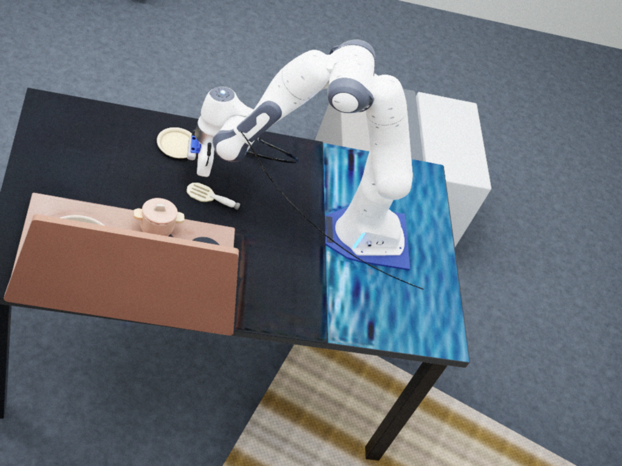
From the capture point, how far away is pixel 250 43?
456.4cm

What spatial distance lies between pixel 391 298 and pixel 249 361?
31.83 inches

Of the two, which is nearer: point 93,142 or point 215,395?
point 93,142

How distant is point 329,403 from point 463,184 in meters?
0.961

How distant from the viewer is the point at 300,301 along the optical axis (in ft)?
9.065

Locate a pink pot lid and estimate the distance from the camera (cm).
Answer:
(157, 212), 267.3 cm

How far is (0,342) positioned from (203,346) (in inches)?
34.54

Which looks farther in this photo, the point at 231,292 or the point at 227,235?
the point at 227,235

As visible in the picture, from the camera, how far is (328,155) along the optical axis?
3.169 metres

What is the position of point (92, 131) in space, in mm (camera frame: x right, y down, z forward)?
(-672, -313, 2956)

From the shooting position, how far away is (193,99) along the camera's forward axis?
13.876ft

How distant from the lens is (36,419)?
3.117 metres

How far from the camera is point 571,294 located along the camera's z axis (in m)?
4.101

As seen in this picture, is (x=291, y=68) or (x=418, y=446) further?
(x=418, y=446)

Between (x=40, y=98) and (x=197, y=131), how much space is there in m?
0.564

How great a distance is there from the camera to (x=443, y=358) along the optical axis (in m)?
2.773

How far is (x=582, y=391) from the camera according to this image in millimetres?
3790

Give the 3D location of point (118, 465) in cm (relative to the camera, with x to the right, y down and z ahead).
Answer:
(-61.9, 75.1, 309.3)
